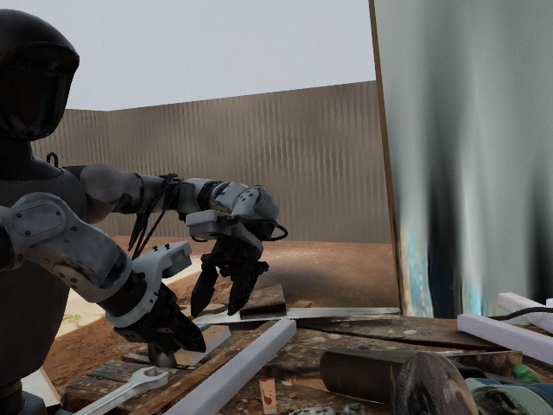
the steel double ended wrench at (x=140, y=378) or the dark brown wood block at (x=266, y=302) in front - The steel double ended wrench
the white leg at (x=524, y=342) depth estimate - 724 mm
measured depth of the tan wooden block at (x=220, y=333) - 623 mm
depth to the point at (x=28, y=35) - 579 mm
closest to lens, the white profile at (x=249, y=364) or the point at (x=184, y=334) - The point at (x=184, y=334)
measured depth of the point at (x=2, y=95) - 588 mm
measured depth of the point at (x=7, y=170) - 630 mm
